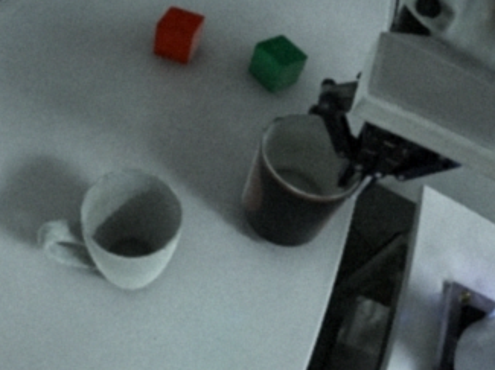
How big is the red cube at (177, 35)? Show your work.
Physical size: about 6.7 cm
Edge pixels: (170, 59), (185, 10)
Size in pixels = sqrt((185 - 170)^2 + (59 - 10)^2) = 51 px
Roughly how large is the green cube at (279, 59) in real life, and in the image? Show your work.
Physical size: about 6.8 cm
Edge pixels: (259, 83), (293, 44)
Size in pixels = sqrt((293 - 259)^2 + (83 - 44)^2) = 52 px
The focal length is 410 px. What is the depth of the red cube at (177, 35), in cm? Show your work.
Distance from the camera = focal length * physical size / size in pixels = 410 * 6.7 / 51 = 53.9 cm
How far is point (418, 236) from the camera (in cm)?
59.9
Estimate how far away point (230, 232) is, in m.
0.39
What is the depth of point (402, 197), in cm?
162.0
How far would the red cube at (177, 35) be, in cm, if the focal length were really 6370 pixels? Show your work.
Distance from the camera = focal length * physical size / size in pixels = 6370 * 6.7 / 51 = 836.8 cm
